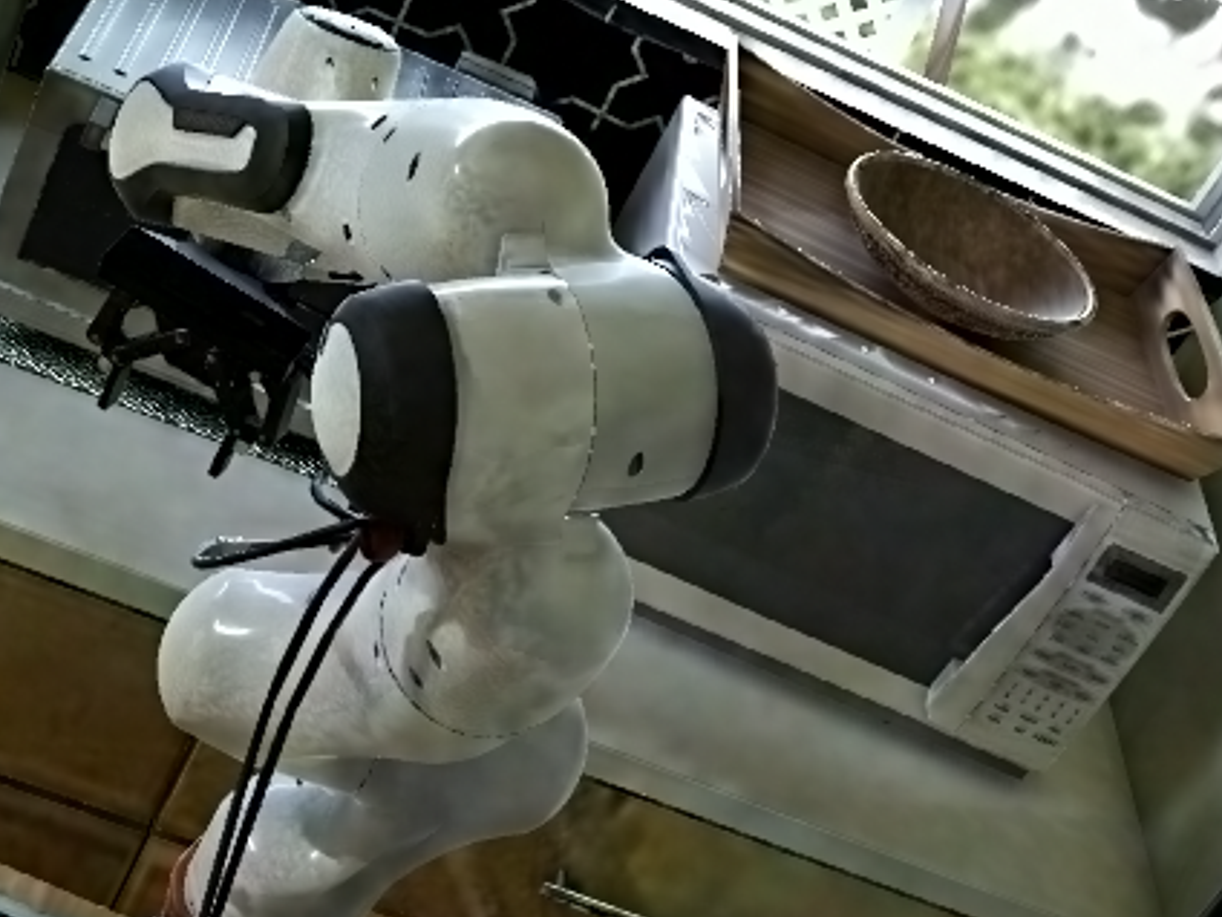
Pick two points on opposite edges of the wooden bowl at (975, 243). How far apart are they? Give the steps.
Real span ≈ 23.8 cm
Edge pixels: (847, 174), (1079, 328)
Span in pixels = √((1079 − 847)² + (328 − 174)²) = 278 px
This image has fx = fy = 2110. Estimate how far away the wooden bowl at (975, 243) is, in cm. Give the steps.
Distance = focal length × real span / span in pixels = 2110 × 23.8 / 278 = 180.6 cm
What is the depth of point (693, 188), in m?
1.83
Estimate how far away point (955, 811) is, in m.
1.82
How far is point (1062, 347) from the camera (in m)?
1.91
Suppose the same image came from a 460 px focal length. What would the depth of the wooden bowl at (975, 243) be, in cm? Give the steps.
Distance = focal length × real span / span in pixels = 460 × 23.8 / 278 = 39.4 cm
